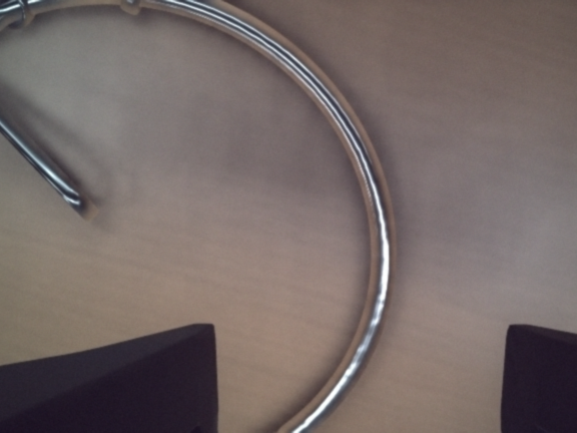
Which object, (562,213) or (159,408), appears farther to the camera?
(562,213)

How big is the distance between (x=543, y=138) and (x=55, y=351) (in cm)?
9.0

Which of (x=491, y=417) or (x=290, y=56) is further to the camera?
(x=491, y=417)

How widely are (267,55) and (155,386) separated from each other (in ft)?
0.238

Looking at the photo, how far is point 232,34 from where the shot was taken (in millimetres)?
135

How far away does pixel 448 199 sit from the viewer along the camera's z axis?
145 millimetres

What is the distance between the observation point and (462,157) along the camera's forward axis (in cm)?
14.3

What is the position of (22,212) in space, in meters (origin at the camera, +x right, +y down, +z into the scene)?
(-0.044, -0.001, 0.150)

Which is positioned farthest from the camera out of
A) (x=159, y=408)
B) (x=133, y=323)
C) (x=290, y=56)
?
(x=133, y=323)

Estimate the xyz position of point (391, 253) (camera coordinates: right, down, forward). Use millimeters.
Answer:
(17, 6, 144)

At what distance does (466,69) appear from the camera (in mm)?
138

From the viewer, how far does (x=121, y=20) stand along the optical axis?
13.9 cm

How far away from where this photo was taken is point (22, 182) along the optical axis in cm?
14.8

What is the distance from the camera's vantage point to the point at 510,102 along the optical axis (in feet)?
0.459

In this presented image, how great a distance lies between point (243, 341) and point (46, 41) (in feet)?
0.194

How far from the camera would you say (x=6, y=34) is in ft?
0.461

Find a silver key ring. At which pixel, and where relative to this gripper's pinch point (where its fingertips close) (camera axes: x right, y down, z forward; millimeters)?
(225,19), offset (-18, -49, 23)

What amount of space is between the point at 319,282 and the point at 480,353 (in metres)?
0.031
